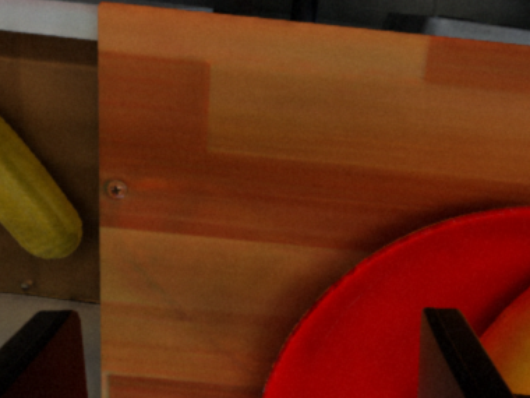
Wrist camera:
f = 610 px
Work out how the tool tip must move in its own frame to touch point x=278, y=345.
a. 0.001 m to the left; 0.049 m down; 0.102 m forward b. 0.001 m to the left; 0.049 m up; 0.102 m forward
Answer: a
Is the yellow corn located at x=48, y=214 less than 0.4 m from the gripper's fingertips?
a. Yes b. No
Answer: a
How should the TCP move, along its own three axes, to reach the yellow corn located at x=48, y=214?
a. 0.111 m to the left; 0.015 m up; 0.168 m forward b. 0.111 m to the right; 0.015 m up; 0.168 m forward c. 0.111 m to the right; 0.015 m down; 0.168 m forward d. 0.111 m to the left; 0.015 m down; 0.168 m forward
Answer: d
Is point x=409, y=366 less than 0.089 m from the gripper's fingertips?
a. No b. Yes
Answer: a
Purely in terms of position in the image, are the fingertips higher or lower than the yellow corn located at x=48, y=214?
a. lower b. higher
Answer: a
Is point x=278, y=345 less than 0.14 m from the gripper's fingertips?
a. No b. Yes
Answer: b
